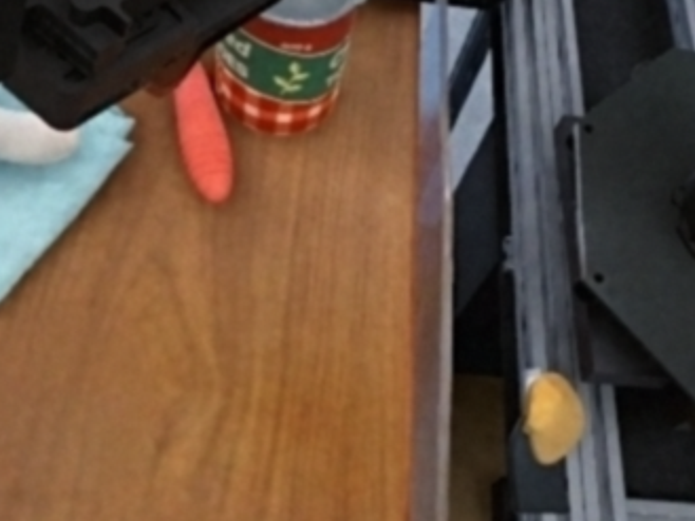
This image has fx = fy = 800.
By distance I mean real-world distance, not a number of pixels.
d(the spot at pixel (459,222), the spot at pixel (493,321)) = 111 millimetres.
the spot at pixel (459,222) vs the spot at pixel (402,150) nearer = The spot at pixel (402,150).
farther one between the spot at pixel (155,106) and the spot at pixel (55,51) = The spot at pixel (155,106).
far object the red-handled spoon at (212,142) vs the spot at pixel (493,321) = The spot at pixel (493,321).
